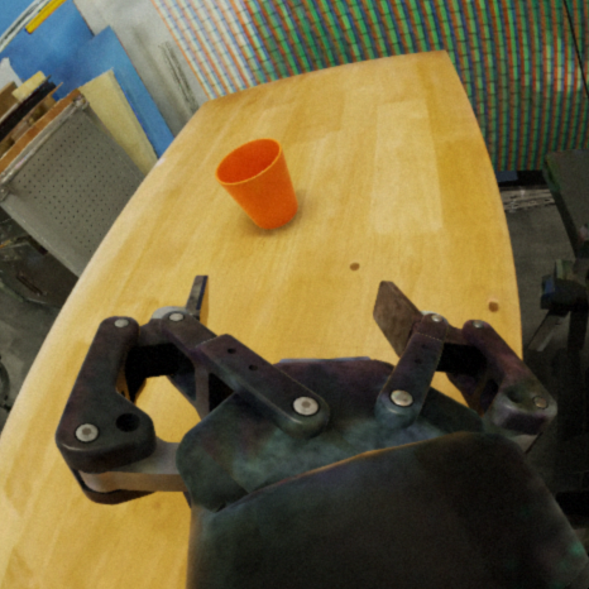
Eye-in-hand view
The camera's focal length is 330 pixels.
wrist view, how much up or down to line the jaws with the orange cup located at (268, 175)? Up 0.036 metres
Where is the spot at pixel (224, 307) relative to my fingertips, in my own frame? Left 0.045 metres, then down 0.097 metres, then forward 0.144 metres
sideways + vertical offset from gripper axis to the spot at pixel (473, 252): Right 0.178 metres, then down 0.011 metres
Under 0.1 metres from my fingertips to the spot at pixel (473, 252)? No
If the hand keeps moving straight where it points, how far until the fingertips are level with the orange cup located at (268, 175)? Approx. 0.168 metres
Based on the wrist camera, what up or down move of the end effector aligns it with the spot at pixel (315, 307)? Down 0.073 metres
